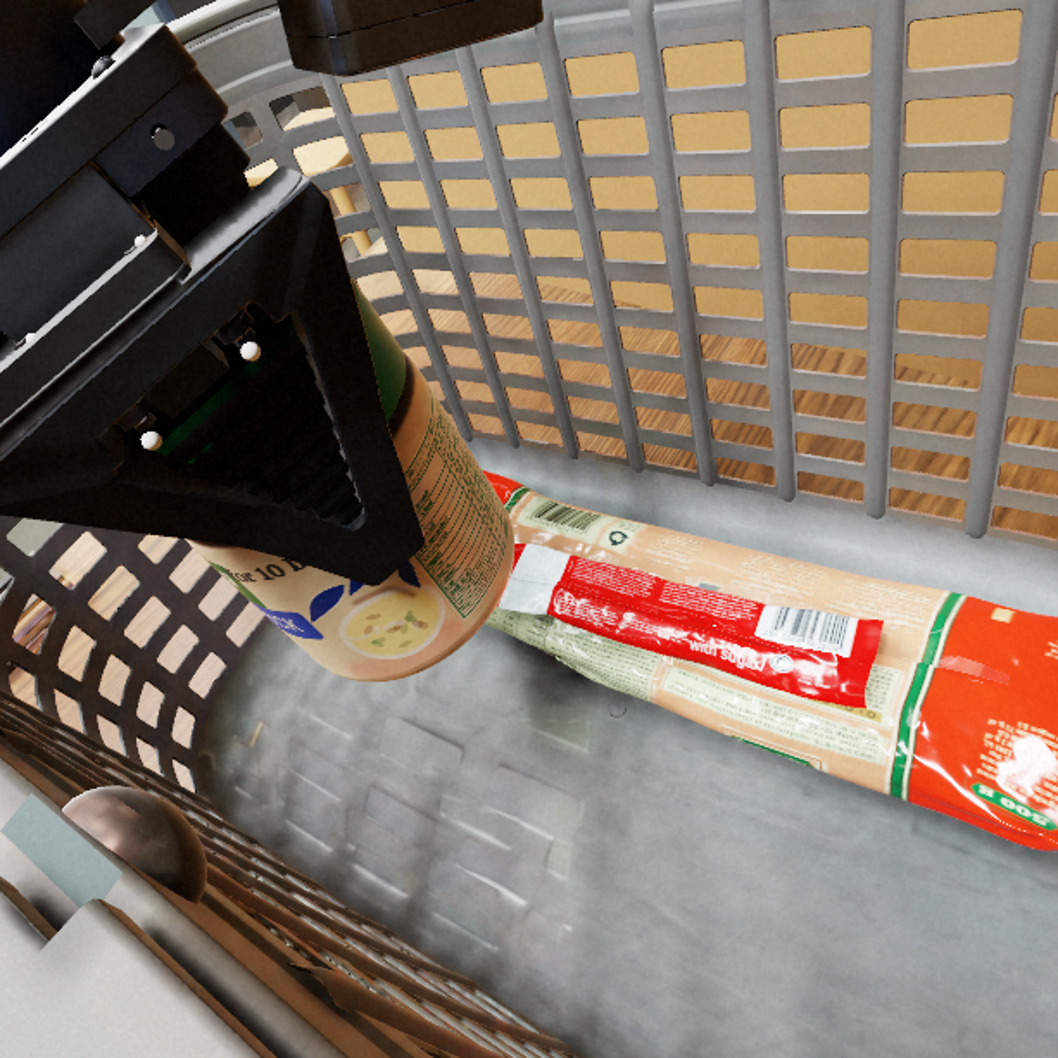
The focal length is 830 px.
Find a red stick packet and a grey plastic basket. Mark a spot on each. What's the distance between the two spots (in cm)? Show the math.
Red stick packet: pixel (653, 604), depth ~ 32.4 cm
Grey plastic basket: pixel (195, 974), depth ~ 7.9 cm
Difference in the image plane ~ 10.2 cm
Depth difference = 32.4 - 7.9 = 24.5 cm
Straight-line distance = sqrt(difference in the image plane**2 + depth difference**2) = sqrt(10.2**2 + 24.5**2) = 26.5 cm
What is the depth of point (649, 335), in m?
0.545
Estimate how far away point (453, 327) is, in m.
0.628
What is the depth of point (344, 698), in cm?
39.3
